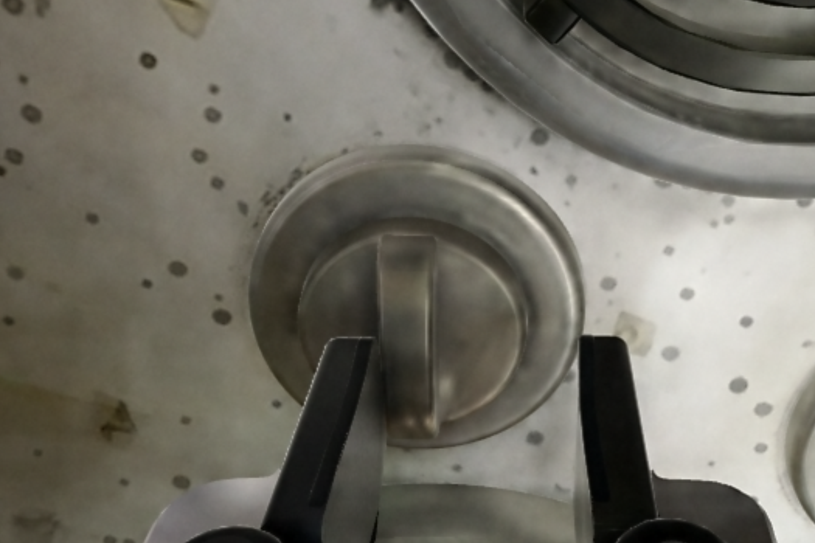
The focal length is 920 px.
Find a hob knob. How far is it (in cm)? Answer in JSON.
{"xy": [471, 325], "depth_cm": 13.9}
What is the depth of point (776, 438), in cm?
16.5
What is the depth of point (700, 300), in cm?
15.1
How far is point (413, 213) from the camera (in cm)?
13.7
